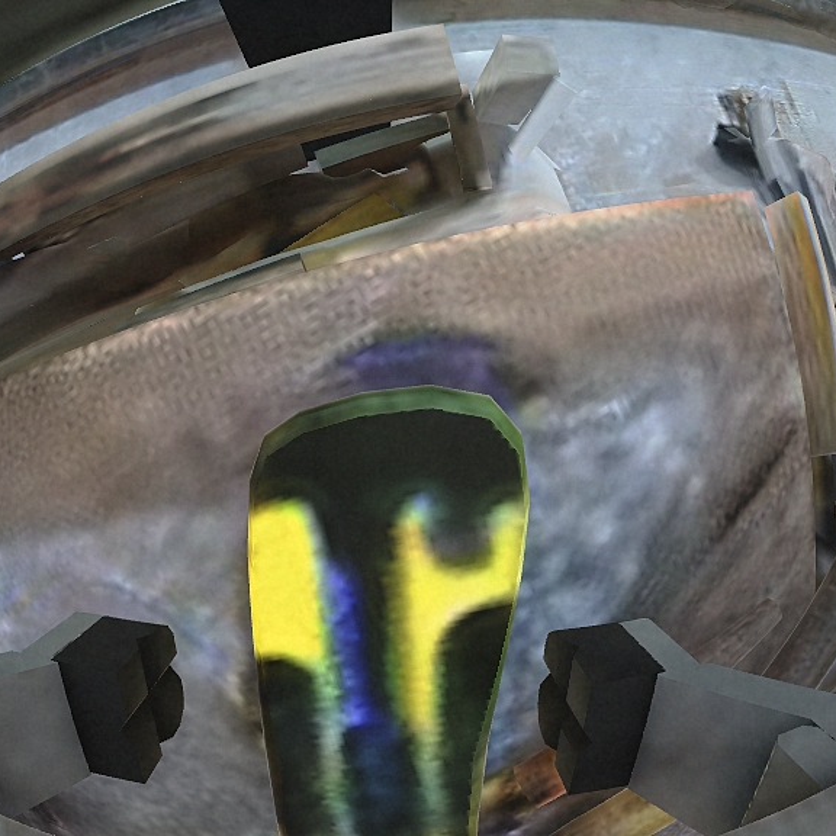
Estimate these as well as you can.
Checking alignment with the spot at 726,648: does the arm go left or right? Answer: right
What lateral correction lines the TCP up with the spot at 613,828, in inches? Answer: 2.0 inches right
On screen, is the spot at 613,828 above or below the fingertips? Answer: below
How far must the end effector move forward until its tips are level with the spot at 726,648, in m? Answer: 0.010 metres
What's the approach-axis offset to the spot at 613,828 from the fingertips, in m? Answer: 0.006 metres
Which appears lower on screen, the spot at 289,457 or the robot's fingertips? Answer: the robot's fingertips
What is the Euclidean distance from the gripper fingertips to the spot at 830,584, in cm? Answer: 9.8 centimetres
